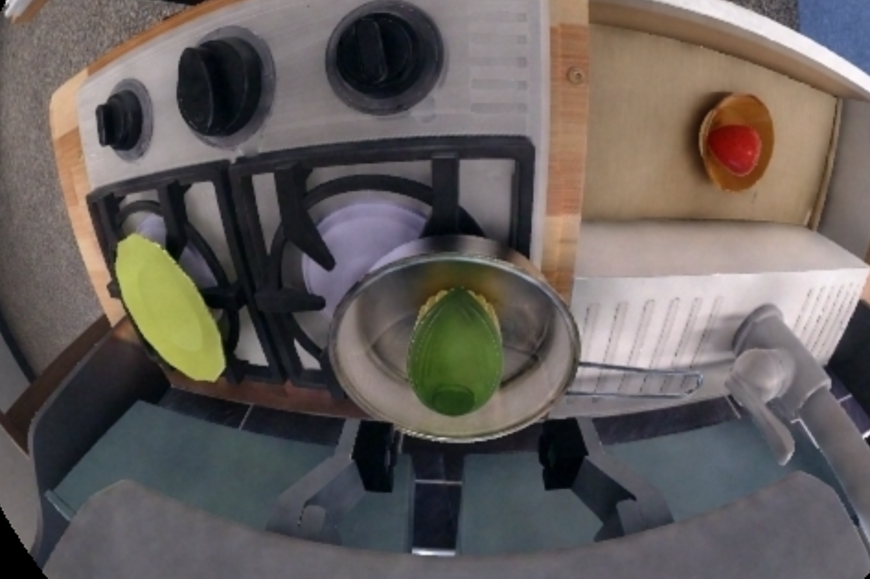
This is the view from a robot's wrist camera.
forward distance from the gripper tips along the approach axis to the yellow-green plate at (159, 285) (metres): 0.057
gripper nearer the stove knob at (232, 103) vs the spot at pixel (181, 138): stove knob at (232, 103)
required TCP move to reach the silver pot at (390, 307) (metres; positive means left and down and forward): [+0.032, -0.013, +0.058]
the tap lever fingertip range (metres): 0.176
fingertips to the spot at pixel (372, 287) along approach axis (metres): 0.057
